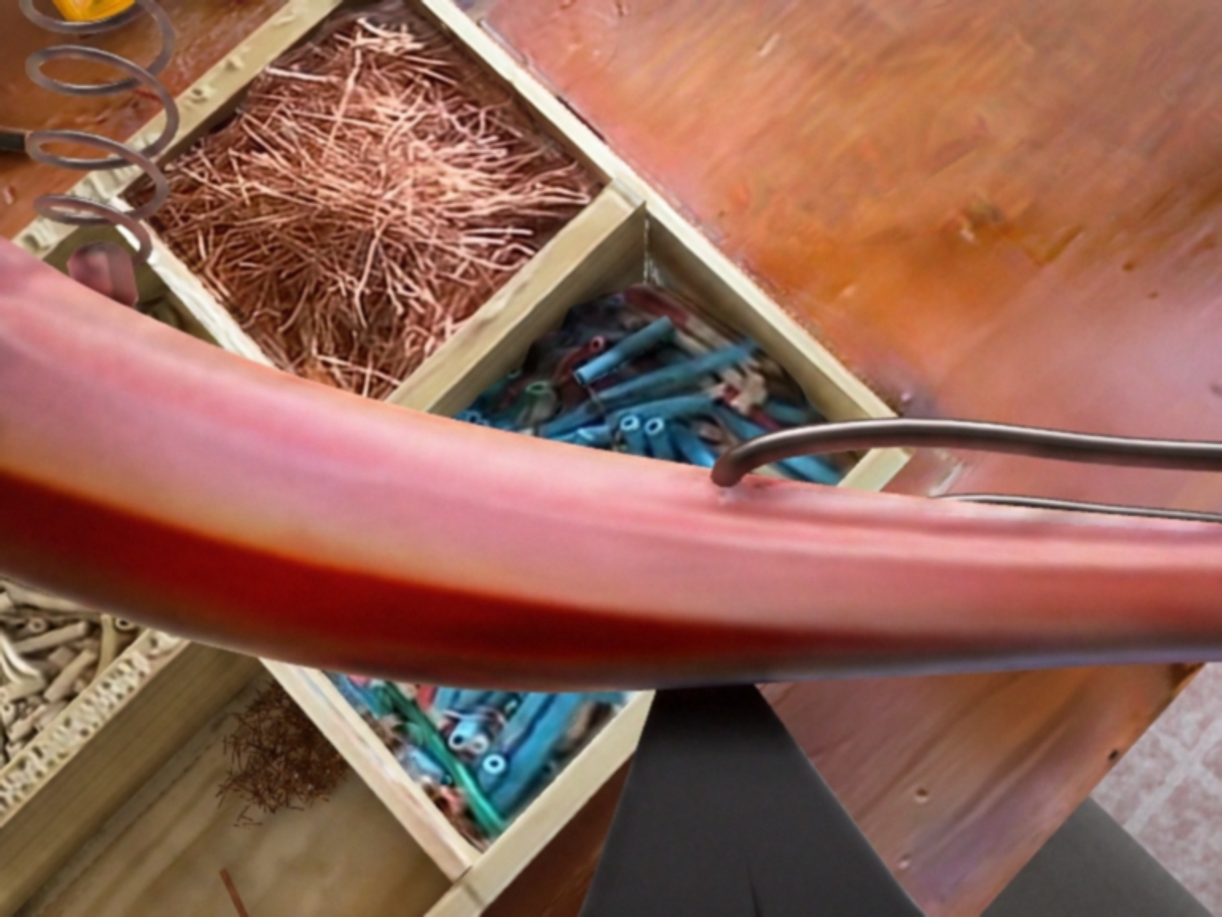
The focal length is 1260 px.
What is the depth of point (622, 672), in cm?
7.2
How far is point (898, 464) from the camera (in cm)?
20.6
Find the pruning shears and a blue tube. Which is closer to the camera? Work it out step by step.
Pruning shears: at (241, 476), depth ≈ 7.2 cm
Blue tube: at (659, 325), depth ≈ 22.3 cm
Comparison: 7.2 < 22.3
Answer: pruning shears
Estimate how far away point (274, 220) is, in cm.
21.5
